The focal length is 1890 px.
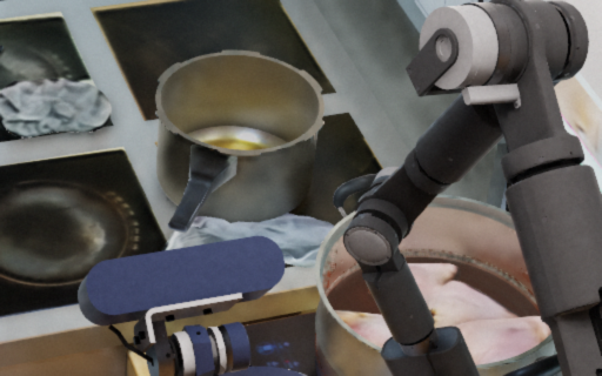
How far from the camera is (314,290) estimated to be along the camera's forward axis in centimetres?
253.1

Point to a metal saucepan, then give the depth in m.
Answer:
(242, 131), 2.752 m

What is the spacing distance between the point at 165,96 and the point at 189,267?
1.216 m

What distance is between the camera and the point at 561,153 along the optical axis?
166.2 cm

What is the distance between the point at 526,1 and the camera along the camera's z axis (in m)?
1.704

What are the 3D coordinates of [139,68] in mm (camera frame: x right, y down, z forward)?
(-245, -181, 2869)

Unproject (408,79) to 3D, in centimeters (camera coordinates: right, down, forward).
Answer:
(15.5, -15.7, 273.0)

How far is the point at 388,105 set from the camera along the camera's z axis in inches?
110.98

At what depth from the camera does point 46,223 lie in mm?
2572

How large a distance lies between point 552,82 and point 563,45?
4.4 centimetres

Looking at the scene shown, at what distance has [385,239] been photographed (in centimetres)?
193.2

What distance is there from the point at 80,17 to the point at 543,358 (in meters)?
1.099

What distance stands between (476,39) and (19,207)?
1098 mm

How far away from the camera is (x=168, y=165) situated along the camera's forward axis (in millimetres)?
2590

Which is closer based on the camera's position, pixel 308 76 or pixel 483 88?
pixel 483 88

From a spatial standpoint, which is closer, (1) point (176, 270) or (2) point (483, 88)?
(1) point (176, 270)

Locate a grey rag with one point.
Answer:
(74, 108)

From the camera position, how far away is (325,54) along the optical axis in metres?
2.942

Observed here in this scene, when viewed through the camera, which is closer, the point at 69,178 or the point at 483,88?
the point at 483,88
